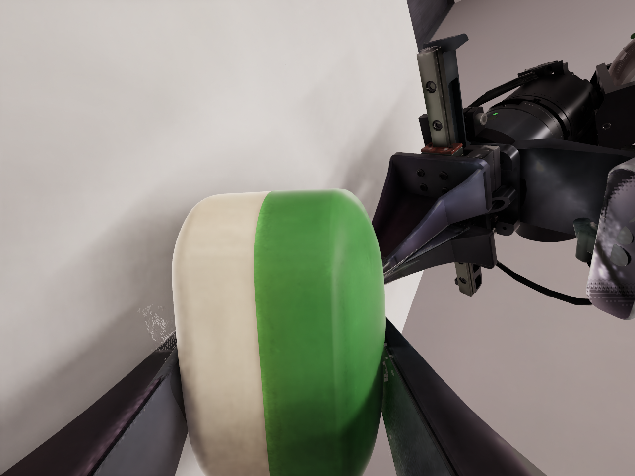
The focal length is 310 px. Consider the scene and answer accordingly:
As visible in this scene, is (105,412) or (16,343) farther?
(16,343)

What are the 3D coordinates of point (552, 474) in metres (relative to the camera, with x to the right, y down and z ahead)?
(0.332, 0.334, 0.436)

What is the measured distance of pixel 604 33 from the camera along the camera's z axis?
4.089 feet

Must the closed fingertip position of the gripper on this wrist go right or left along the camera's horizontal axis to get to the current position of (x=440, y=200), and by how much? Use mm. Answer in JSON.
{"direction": "right", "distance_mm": 72}

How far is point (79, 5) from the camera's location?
0.322 feet

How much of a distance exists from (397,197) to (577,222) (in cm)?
9.1

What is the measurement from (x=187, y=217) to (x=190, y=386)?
0.137 ft

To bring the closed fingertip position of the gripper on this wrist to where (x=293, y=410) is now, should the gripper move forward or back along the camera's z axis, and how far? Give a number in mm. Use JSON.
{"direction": "back", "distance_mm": 38}

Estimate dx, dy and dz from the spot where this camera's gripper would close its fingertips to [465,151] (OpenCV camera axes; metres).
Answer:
(0.090, -0.076, 0.058)

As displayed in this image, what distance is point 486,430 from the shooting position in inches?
2.51

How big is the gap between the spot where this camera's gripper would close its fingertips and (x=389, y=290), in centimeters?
19.9

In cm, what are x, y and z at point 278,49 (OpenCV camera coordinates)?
(-2.2, -10.3, 16.8)

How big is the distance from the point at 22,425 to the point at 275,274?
9.2cm

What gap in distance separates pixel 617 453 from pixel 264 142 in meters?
0.62

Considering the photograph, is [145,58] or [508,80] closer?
[145,58]

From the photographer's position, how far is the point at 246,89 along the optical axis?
15.2cm

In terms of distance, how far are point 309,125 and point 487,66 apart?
1729 mm

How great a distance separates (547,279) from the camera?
0.63 metres

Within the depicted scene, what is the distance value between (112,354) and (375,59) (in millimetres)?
272

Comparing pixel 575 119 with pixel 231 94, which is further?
pixel 575 119

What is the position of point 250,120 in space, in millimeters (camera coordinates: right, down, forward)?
(-33, -59, 154)

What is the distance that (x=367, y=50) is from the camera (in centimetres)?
24.8

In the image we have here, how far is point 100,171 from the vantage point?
0.339 feet

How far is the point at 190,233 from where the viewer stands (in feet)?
0.24

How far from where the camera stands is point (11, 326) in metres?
0.09

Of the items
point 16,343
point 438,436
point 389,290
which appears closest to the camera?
point 438,436

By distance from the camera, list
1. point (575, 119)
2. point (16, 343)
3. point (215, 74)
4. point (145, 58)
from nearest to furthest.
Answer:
point (16, 343) → point (145, 58) → point (215, 74) → point (575, 119)
